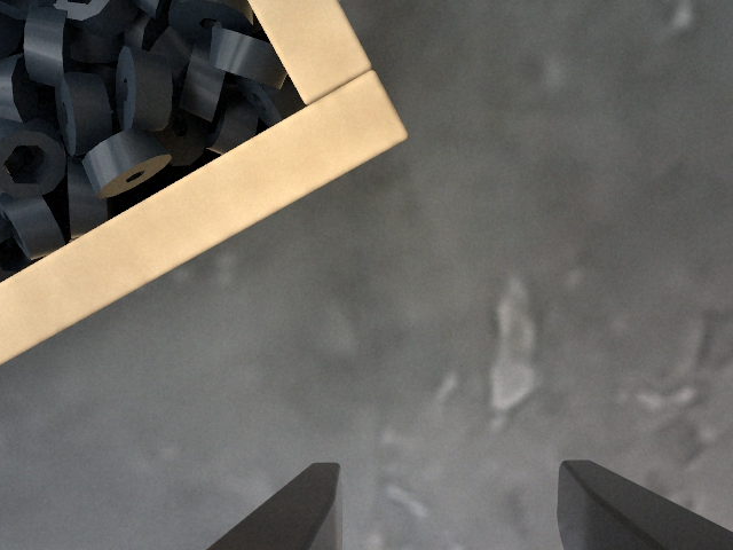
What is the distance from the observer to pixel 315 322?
19.7 centimetres

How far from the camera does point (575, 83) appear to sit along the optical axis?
0.599 ft

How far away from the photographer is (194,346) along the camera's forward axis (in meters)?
0.20

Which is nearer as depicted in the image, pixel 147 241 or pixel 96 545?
pixel 147 241

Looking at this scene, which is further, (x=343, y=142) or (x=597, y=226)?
(x=597, y=226)

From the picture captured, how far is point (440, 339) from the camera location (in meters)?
0.20

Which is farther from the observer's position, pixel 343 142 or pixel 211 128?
pixel 211 128

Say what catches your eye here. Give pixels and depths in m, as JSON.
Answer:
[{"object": "light wooden parts box", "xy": [227, 199], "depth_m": 0.103}]

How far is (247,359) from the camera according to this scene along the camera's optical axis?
19.9 cm

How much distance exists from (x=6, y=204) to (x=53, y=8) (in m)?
0.04

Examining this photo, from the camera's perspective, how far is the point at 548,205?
7.46 inches

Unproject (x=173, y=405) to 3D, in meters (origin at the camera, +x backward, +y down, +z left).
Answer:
(-0.203, 0.036, 0.053)

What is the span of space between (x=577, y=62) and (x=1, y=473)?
0.19 metres

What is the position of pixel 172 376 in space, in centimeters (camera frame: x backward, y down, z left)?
(-20.1, 2.8, 5.3)

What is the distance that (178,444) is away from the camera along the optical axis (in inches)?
8.08

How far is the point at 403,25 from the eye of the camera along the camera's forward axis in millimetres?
180

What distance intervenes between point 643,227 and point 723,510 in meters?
0.09

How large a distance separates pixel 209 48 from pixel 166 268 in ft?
0.18
